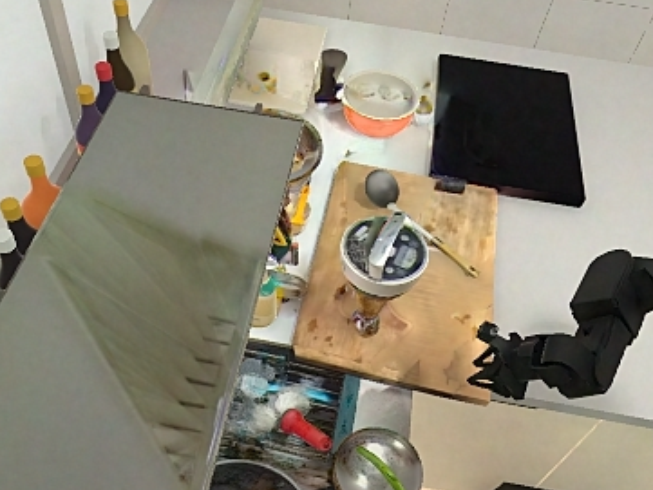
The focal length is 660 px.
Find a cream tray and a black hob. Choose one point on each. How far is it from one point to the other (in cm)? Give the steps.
Cream tray: pixel (264, 78), depth: about 189.0 cm
Black hob: pixel (516, 122), depth: about 180.9 cm
Gap across the image: about 70.9 cm
Depth gap = 189.0 - 180.9 = 8.1 cm
Straight-line distance = sqrt(gap across the image^2 + depth gap^2) = sqrt(70.9^2 + 8.1^2) = 71.4 cm
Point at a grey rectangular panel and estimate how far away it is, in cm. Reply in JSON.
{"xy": [51, 471], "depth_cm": 67.7}
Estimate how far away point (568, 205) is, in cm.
166.5
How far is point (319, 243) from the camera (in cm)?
151.1
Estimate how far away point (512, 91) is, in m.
1.894
